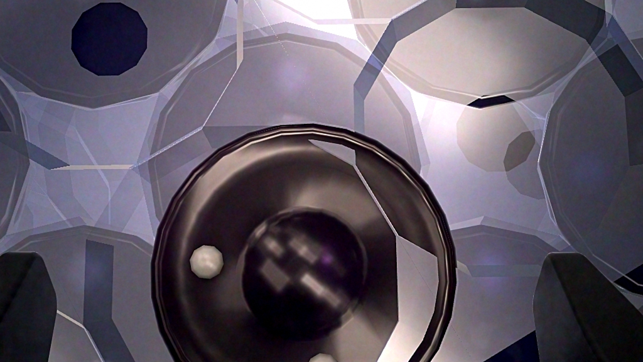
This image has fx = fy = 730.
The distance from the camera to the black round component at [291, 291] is 10 cm.
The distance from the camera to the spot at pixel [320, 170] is 11 cm.
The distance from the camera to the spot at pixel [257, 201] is 11 cm.
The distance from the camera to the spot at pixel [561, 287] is 8 cm.
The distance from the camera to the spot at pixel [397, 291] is 11 cm.
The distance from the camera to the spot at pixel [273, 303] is 11 cm.
